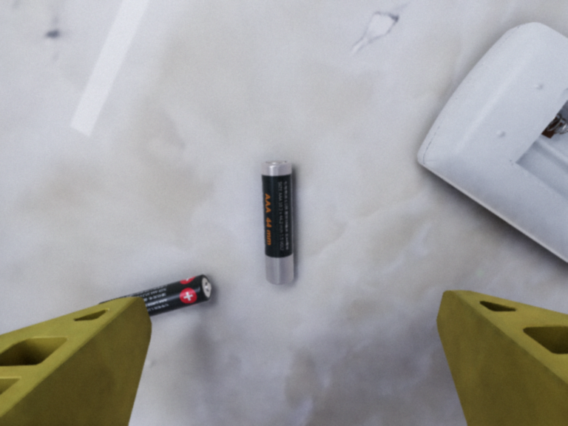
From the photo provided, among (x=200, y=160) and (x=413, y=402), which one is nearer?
(x=200, y=160)

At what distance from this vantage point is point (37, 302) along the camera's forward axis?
0.452 feet

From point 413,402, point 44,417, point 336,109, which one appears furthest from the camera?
point 413,402

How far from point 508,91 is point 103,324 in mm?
116

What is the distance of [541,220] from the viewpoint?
0.103 metres

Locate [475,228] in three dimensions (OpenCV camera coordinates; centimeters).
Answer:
(7.0, 0.6, 12.6)

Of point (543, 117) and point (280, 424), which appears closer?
point (543, 117)

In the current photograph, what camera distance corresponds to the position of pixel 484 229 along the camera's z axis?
0.126 meters

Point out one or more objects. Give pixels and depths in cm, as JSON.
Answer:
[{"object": "black battery", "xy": [184, 299], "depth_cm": 12.4}]

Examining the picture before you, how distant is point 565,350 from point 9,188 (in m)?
0.169

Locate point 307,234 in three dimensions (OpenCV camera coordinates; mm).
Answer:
(9, 8, 128)

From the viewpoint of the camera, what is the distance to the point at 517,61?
0.303 ft

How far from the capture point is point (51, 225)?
0.128 metres

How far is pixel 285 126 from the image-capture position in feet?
0.383

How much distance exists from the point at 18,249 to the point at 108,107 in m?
0.067

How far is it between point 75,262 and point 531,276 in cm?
17.4

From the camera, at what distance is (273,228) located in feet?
0.381

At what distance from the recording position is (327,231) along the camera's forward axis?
127 millimetres
